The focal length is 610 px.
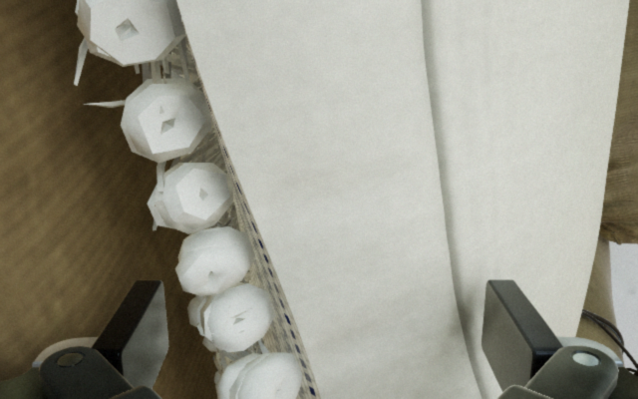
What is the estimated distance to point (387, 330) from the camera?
6.15 inches

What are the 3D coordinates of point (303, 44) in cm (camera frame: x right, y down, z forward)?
(-0.3, -2.8, 11.0)

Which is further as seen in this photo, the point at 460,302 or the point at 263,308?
the point at 460,302

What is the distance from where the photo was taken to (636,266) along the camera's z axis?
3.969 ft

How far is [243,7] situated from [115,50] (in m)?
0.025

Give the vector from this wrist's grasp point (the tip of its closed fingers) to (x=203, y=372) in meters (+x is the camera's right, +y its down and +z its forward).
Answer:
(-0.045, 0.038, 0.052)

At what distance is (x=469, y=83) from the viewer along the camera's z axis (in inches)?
5.35

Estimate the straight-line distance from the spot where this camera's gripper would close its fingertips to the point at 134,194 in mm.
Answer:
65

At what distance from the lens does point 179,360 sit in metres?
0.210

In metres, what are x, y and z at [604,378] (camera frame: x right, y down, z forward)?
(0.053, 0.033, 0.112)

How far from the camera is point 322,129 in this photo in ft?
0.392

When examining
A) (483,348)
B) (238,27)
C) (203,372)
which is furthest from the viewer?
(203,372)

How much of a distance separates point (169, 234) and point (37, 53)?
0.268ft

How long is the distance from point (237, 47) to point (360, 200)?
1.79 inches

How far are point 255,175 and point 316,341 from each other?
49mm

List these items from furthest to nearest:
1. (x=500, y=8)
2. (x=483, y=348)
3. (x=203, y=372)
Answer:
(x=203, y=372) > (x=483, y=348) > (x=500, y=8)

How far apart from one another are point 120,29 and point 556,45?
0.112 metres

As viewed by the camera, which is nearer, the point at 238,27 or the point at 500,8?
the point at 238,27

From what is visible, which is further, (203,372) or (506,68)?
(203,372)

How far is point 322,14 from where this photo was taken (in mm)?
110

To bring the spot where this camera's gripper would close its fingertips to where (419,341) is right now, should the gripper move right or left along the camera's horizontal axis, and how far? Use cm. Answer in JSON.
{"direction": "right", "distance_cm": 2.5}

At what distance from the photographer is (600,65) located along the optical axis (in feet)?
0.637

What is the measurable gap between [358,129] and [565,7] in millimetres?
75

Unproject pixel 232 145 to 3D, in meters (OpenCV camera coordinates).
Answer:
(-0.016, -0.010, 0.113)

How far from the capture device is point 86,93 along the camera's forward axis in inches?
6.28

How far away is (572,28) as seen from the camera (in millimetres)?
165

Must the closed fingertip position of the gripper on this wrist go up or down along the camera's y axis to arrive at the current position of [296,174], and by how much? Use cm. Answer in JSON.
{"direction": "up", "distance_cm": 3.2}
